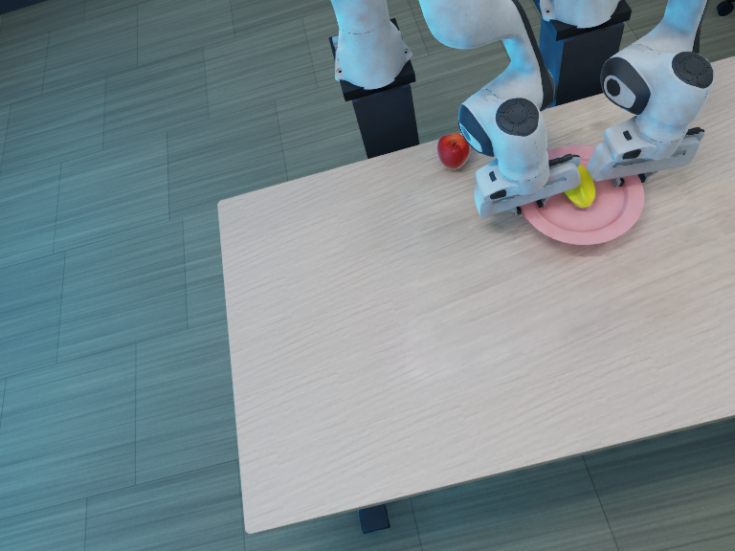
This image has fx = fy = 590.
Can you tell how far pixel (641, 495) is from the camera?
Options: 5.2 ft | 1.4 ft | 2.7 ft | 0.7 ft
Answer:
5.2 ft
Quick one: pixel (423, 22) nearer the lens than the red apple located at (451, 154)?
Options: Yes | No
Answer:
No
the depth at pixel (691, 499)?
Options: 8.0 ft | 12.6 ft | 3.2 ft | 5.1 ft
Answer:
5.1 ft
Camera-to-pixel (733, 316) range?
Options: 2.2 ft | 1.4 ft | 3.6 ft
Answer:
3.6 ft
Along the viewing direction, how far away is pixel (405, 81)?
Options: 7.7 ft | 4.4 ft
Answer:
4.4 ft
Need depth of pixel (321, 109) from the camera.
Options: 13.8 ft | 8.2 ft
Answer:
8.2 ft
